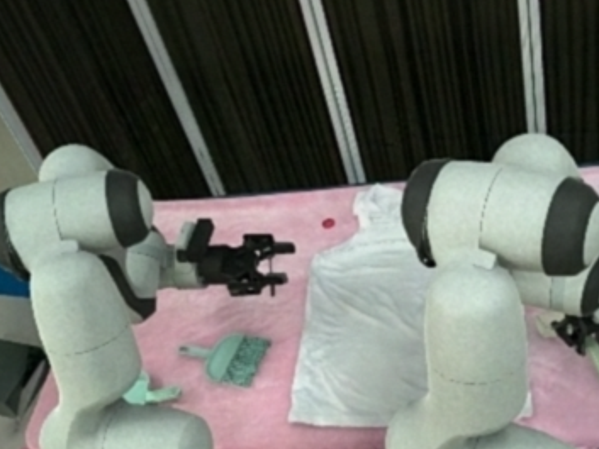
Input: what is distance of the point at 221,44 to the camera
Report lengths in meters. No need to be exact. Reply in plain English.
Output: Close to 2.2 m.
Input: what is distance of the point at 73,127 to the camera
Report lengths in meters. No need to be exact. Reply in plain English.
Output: Close to 2.1 m.
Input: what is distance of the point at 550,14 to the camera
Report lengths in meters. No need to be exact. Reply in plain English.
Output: Close to 1.8 m.
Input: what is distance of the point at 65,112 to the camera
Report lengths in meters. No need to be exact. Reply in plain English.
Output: Close to 2.1 m.
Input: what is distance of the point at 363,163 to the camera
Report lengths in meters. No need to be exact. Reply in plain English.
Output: Close to 2.3 m.
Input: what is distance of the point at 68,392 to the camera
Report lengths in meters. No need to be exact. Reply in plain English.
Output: Close to 1.1 m.
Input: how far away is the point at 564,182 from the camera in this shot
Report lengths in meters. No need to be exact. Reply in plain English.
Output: Looks like 0.8 m.
